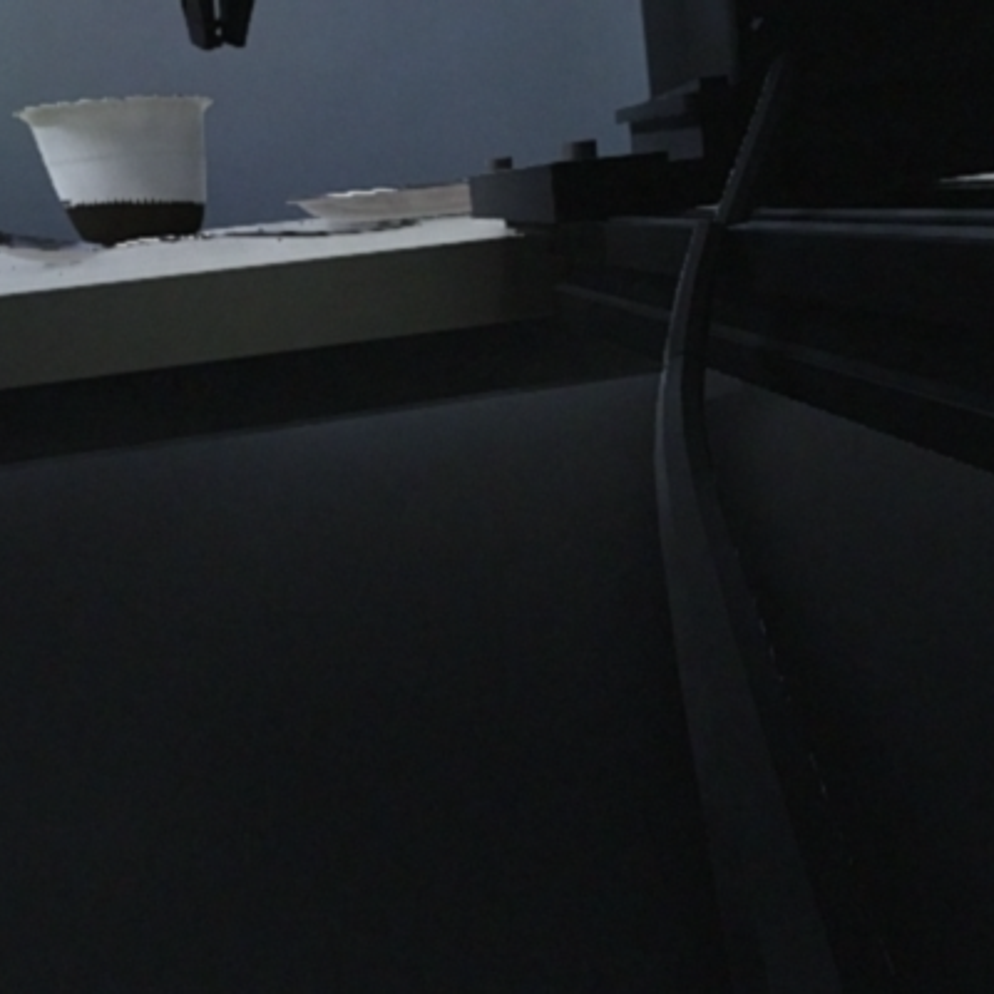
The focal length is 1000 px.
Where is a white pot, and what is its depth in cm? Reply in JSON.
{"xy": [98, 155], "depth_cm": 62.1}
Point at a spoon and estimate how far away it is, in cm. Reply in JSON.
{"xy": [36, 252], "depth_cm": 41.8}
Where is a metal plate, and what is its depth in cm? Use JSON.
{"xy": [408, 202], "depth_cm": 52.1}
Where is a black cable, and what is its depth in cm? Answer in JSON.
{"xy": [803, 918], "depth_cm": 3.8}
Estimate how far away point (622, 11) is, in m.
1.22
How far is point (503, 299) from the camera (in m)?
0.30
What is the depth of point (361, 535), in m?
0.11
